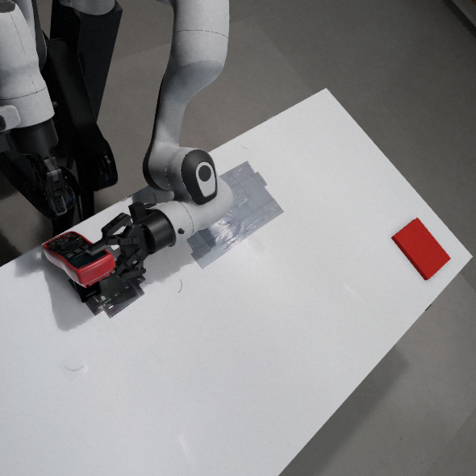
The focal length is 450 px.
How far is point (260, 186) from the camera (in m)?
1.210
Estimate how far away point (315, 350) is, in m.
1.074
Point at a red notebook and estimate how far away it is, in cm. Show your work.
Pixel: (409, 239)
Endpoints: (404, 227), (438, 270)
Span in the image = √((438 - 404)² + (270 - 227)²) = 55 px
Real span ≈ 15.0 cm
Distance from the camera = focal length × real span / span in the image = 450 × 15.0 / 55 = 122.7 cm
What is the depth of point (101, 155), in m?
1.282
